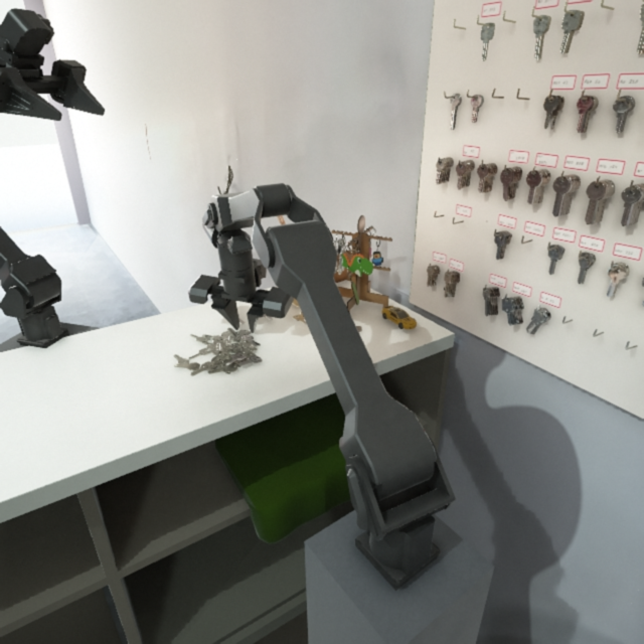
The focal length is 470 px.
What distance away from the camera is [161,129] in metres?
2.303

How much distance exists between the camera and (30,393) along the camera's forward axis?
2.469 ft

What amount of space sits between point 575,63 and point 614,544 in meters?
0.719

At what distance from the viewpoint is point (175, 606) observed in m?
0.950

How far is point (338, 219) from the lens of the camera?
120.1 cm

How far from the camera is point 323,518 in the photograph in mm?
1134

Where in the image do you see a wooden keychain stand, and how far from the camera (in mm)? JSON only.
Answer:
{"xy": [362, 236], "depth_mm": 964}

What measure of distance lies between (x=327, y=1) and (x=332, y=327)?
2.898 ft

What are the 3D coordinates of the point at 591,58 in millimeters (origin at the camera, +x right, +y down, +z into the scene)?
(340, -333, 597)

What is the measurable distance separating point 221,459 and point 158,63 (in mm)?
1916

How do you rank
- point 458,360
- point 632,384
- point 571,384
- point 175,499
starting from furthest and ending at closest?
point 458,360
point 175,499
point 571,384
point 632,384

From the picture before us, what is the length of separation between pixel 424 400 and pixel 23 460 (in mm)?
734

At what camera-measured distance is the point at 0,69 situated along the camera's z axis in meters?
0.597

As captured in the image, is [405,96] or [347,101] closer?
[405,96]

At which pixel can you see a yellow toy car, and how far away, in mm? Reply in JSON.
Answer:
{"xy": [395, 317], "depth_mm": 942}

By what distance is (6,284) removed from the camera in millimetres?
825

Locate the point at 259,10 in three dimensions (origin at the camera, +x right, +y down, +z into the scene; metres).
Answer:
(-0.170, -0.844, 1.280)

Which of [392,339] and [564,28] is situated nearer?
[564,28]

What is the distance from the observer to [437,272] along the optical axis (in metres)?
0.907
